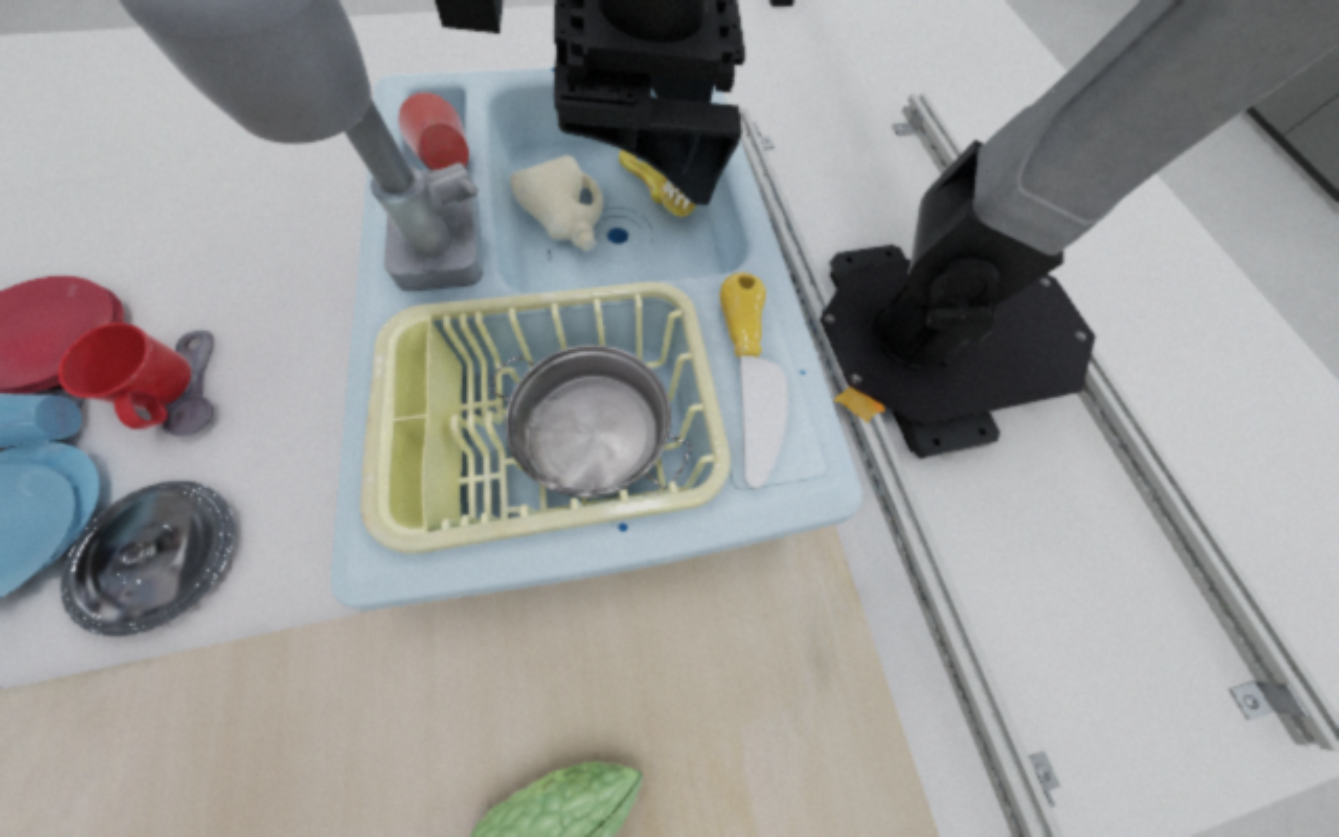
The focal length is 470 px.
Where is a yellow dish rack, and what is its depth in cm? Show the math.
Pixel: (417, 473)
Opposite edges: (364, 438), (713, 380)
Apparent size = √((713 - 364)² + (438 - 380)²) = 354 px
Real size ≈ 18.5 cm
Depth = focal length × real size / apparent size = 470 × 18.5 / 354 = 24.6 cm
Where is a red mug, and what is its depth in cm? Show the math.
Pixel: (160, 375)
Opposite edges: (106, 403), (147, 332)
Apparent size = √((147 - 106)² + (403 - 332)²) = 82 px
Real size ≈ 5.2 cm
Depth = focal length × real size / apparent size = 470 × 5.2 / 82 = 29.8 cm
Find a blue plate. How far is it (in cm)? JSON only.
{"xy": [80, 467], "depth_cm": 31.7}
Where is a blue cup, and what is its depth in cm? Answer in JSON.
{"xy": [30, 425], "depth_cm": 30.4}
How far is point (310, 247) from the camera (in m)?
0.410
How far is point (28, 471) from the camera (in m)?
0.311
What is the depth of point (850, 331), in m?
0.385
